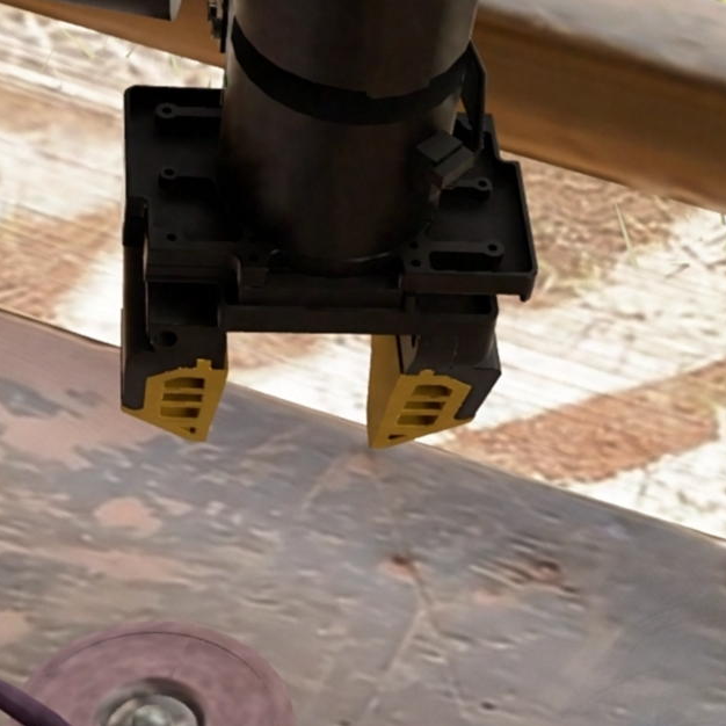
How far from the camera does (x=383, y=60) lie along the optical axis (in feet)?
1.773

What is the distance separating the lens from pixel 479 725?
0.824 metres

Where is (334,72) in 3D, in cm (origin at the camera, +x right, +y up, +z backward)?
(-0.6, 6.6, -54.3)

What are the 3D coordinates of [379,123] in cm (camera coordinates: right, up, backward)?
(0.4, 5.6, -55.5)

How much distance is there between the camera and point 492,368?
61.8cm

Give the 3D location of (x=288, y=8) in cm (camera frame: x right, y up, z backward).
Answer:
(-1.7, 7.9, -53.5)

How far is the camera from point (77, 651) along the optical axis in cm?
71.0

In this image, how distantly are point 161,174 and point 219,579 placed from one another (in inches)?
12.04

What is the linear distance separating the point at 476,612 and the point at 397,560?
0.039 m

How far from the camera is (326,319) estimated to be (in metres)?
0.595

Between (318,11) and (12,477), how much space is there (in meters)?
0.424

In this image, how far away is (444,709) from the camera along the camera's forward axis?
830 millimetres

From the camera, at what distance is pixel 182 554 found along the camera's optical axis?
88.7 cm

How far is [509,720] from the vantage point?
82.6 centimetres

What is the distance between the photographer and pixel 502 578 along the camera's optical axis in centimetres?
88.3

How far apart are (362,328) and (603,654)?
0.292 meters

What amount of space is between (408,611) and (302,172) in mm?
331
